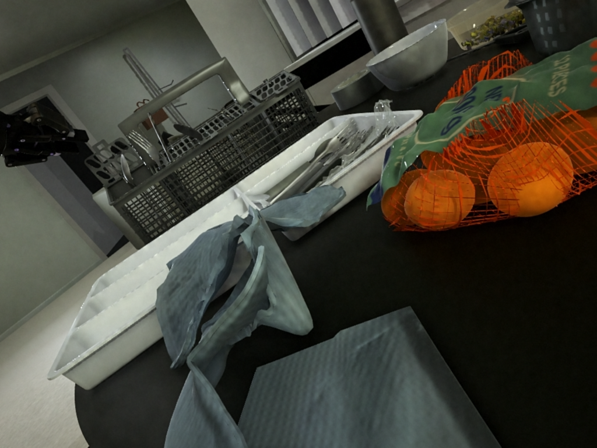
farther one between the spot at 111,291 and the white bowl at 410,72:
white bowl at 410,72
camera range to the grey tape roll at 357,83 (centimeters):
88.3
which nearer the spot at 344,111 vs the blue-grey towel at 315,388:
blue-grey towel at 315,388
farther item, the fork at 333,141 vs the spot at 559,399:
fork at 333,141
